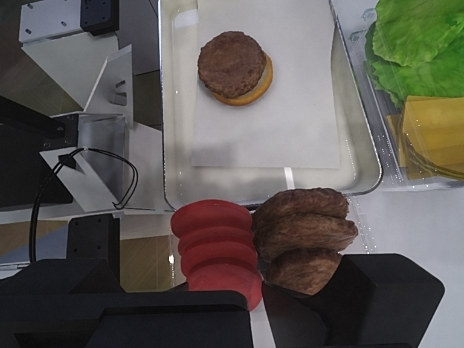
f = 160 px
Which way is the red tomato slice at pixel (244, 249) from the gripper, left or right?
1) right
2) left
-> 1
my fingertips and the clear box at pixel (393, 153), less than 47 cm apart?
1) No
2) Yes
-> 2
Left or right of the gripper: the brown patty at pixel (266, 238)?
1) right
2) left
-> 1
Say whether the spot at pixel (244, 101) is less than 51 cm from the pincer tips.
1) Yes
2) No
-> 1
Please give the three-axis offset from the jaws to the spot at pixel (221, 6).
1) left: 0 cm, down: 32 cm, forward: 22 cm
2) left: 0 cm, up: 32 cm, forward: 22 cm
-> 2
Which way should the end effector shift to line up with the spot at pixel (307, 0), left or right?
1) left
2) right
-> 2
